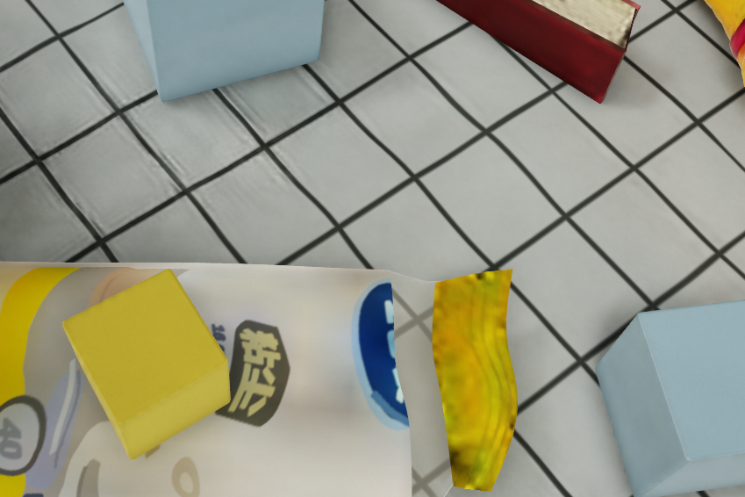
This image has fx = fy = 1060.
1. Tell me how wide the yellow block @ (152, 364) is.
3.6 cm
